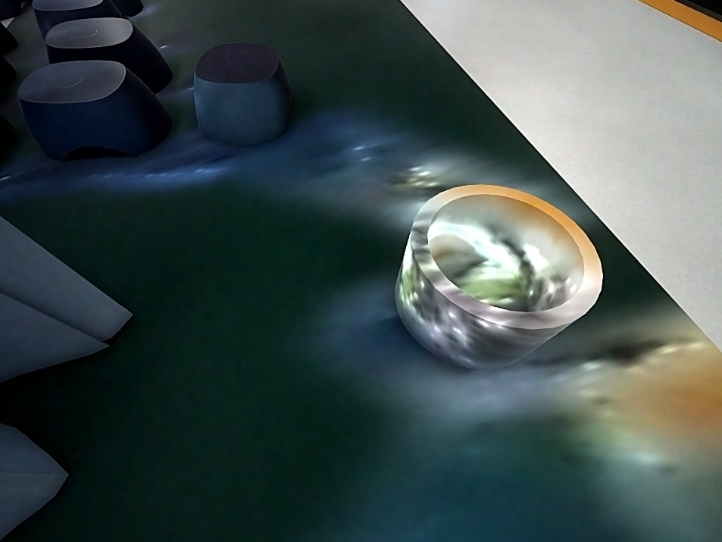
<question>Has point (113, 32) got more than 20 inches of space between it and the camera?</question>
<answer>no</answer>
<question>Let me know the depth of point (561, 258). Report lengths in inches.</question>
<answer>around 6.7 inches</answer>
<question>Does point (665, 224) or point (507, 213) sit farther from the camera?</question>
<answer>point (665, 224)</answer>
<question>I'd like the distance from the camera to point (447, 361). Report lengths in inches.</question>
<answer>around 6.7 inches</answer>
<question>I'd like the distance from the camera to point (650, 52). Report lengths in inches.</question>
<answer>around 17.7 inches</answer>
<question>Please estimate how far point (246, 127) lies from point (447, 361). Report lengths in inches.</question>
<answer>around 9.6 inches</answer>
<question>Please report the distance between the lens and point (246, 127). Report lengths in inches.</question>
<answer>around 10.7 inches</answer>
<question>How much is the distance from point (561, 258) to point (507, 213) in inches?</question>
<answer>around 1.5 inches</answer>
